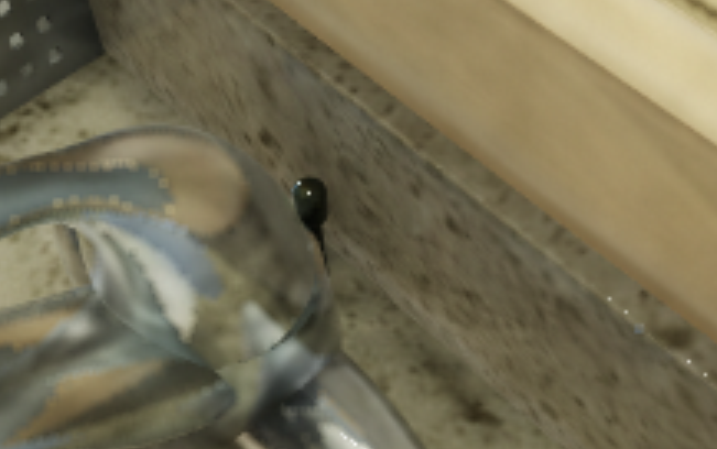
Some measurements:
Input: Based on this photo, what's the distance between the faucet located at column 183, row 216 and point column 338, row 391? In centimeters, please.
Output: ~8 cm.
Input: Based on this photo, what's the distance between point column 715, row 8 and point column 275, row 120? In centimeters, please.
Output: ~16 cm.
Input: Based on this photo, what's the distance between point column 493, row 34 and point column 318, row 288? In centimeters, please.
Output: ~9 cm.
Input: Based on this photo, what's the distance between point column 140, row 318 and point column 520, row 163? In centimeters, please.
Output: ~9 cm.
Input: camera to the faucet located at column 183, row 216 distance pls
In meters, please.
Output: ~0.28 m.
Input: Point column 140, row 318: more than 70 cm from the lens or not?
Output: No.
